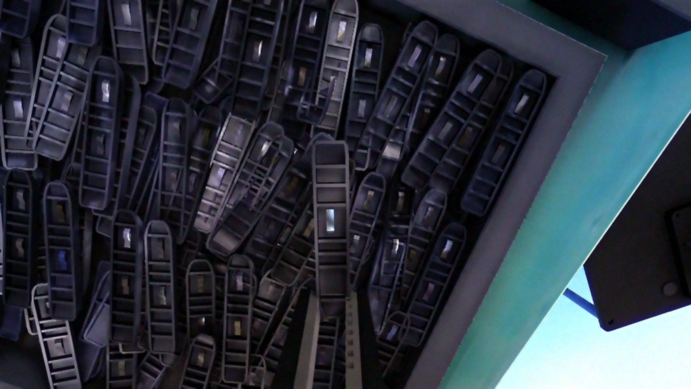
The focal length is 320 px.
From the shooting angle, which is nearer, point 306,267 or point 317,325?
point 317,325

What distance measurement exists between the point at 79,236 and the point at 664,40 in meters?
0.278

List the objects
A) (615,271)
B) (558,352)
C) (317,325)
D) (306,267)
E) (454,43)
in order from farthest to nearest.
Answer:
(558,352) > (615,271) > (306,267) > (454,43) > (317,325)

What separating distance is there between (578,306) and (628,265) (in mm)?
439

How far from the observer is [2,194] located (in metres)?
0.140

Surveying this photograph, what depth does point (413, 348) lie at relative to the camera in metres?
0.156

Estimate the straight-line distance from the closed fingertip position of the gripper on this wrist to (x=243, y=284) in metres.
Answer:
0.047

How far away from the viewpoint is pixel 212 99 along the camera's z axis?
5.24 inches

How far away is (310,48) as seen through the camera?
0.132 metres

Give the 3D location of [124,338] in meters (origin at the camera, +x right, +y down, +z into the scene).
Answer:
(-0.097, 0.063, 0.142)

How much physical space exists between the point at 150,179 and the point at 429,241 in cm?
12.7

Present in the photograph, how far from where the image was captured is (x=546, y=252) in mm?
168

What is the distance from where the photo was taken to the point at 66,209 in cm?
13.5

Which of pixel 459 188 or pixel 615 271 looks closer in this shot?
pixel 459 188

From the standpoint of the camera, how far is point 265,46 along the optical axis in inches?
4.92

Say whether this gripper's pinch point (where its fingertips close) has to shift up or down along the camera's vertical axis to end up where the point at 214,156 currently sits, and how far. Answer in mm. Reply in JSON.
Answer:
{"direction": "up", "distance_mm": 55}

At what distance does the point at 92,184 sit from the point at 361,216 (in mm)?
113

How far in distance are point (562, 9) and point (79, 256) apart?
238 mm

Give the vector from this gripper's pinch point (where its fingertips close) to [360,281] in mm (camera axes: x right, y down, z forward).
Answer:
(12, 4, 46)

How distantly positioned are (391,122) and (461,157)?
0.037 metres

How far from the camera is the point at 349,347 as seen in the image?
8.7 centimetres

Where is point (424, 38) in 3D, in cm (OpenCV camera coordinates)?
(3.1, -6.1, 12.6)

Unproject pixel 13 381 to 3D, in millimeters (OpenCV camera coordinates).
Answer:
(-154, 86, 150)

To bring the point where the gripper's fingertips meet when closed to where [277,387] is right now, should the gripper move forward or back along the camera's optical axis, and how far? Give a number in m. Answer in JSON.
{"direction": "back", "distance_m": 0.039}

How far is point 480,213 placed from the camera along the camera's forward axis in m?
0.133

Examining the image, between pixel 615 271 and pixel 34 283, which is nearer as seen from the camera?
pixel 34 283

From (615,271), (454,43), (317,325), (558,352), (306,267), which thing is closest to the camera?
(317,325)
